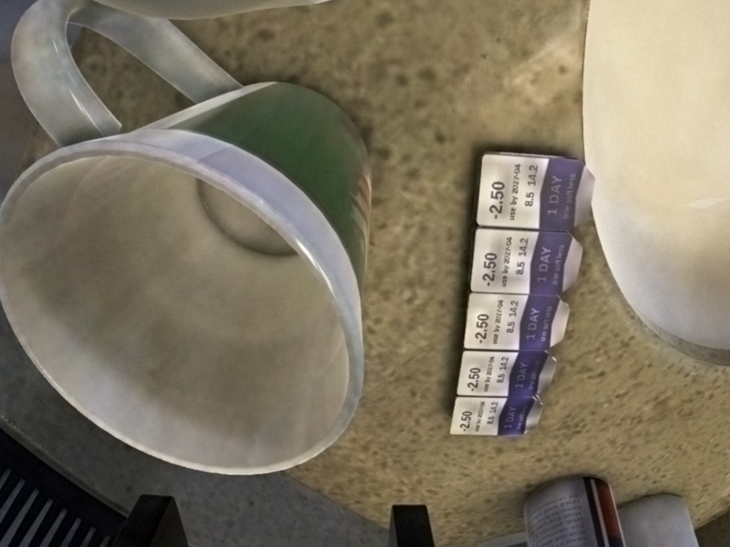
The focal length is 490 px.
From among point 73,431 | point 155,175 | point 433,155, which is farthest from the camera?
point 73,431

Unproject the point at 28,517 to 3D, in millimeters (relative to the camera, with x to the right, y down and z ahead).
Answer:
(-161, 122, 177)

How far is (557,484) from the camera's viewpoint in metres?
0.28

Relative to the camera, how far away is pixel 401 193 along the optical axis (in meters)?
0.19

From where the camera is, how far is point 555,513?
0.26 meters

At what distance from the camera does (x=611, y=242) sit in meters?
0.26

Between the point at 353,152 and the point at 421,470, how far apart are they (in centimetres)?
21.5

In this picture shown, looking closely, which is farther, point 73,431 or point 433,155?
point 73,431

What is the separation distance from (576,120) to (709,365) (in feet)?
0.55

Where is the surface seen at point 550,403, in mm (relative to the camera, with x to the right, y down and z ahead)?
(100, 71, 244)

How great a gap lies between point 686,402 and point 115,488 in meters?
0.32

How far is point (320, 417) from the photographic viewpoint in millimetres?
113

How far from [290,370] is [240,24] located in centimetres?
12.5

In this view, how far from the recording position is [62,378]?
0.377 ft

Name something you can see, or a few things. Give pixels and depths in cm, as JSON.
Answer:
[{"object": "black comb", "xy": [97, 519], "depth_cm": 20.1}, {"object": "mug", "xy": [191, 304], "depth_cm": 16.5}, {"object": "blister strip", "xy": [556, 187], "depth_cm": 17.0}]

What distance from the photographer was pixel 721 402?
9.32 inches

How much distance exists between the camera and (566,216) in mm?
176

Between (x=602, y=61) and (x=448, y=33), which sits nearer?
(x=448, y=33)
